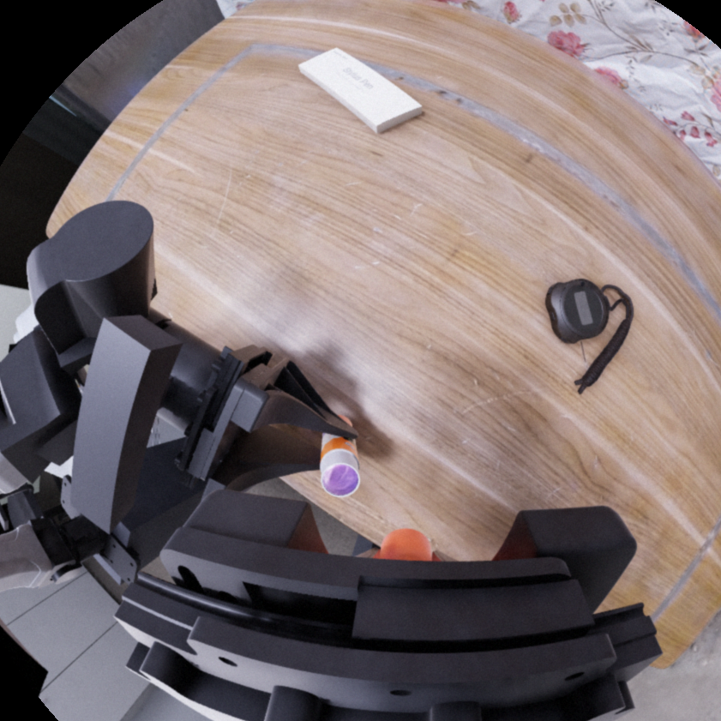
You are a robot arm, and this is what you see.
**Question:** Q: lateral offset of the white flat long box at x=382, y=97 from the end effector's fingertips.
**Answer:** left 1.3 inches

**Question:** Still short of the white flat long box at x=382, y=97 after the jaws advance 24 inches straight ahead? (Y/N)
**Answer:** N

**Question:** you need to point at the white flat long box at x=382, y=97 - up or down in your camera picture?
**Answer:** up

